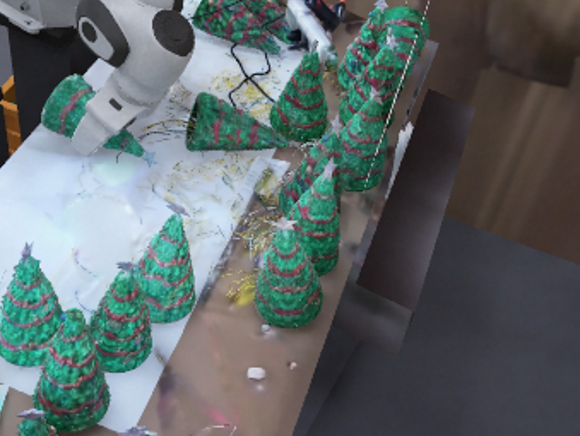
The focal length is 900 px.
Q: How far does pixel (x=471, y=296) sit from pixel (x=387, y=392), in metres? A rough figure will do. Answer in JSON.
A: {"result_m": 0.4}
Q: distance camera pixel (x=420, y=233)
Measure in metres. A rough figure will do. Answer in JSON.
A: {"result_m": 1.3}
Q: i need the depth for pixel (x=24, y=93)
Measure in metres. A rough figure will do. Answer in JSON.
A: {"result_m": 1.8}
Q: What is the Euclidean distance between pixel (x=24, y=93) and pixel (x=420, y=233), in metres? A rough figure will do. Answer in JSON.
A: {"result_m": 0.9}
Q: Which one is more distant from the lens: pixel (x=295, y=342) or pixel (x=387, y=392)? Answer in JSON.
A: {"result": "pixel (x=387, y=392)"}
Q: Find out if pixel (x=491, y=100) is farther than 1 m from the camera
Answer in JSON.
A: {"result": true}
